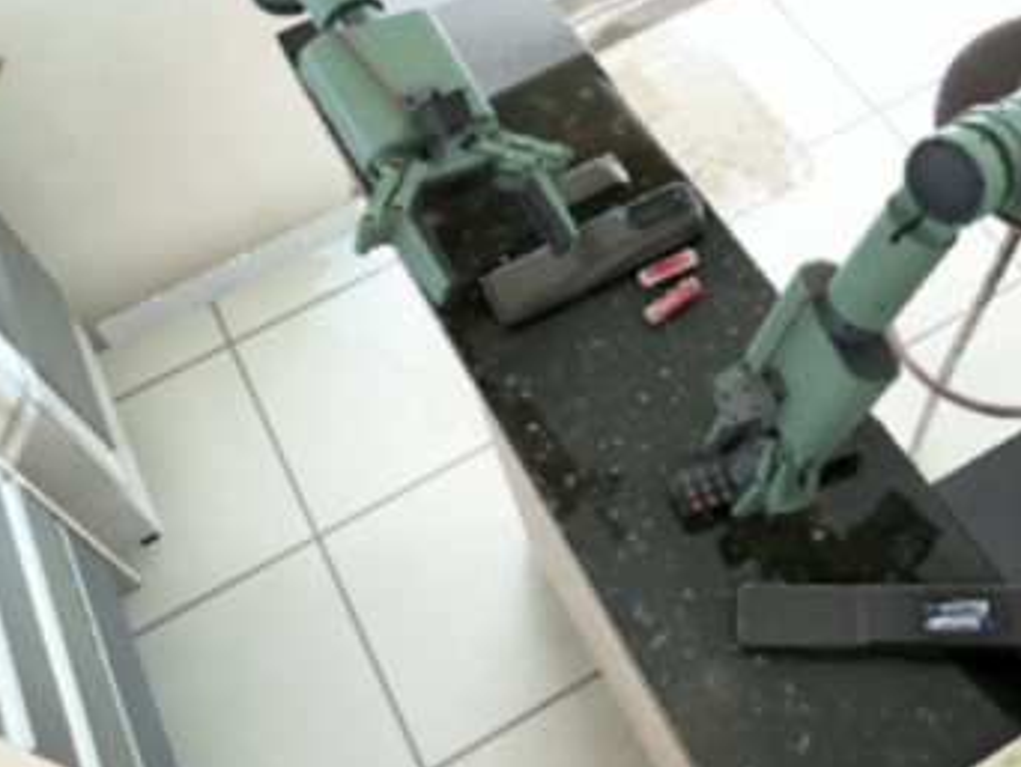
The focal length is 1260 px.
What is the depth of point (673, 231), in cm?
108.6
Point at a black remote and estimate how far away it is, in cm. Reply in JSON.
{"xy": [846, 613], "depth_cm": 90.0}
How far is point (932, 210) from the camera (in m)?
0.717
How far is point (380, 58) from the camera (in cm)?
81.4
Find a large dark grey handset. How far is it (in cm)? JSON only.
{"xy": [506, 285], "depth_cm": 107.1}
